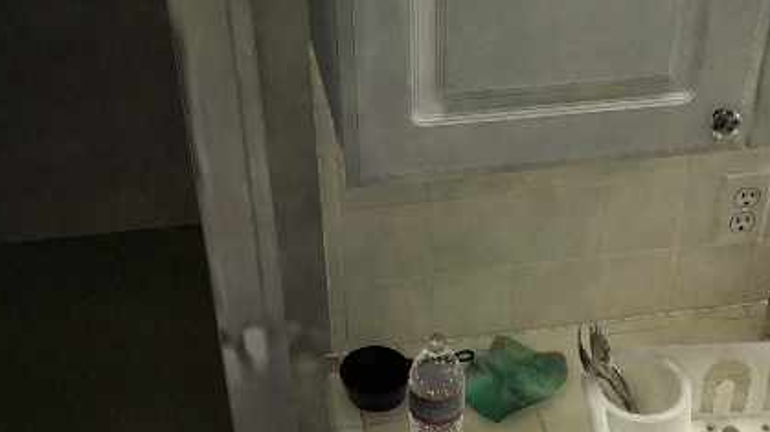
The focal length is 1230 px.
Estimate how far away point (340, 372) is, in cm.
153.3
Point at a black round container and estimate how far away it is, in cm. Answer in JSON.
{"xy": [368, 392], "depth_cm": 156.1}
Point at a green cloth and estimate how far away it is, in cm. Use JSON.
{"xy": [506, 375], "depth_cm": 154.4}
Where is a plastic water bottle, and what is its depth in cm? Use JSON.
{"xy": [440, 381], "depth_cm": 135.3}
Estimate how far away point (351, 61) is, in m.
1.010
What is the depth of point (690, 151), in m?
1.145
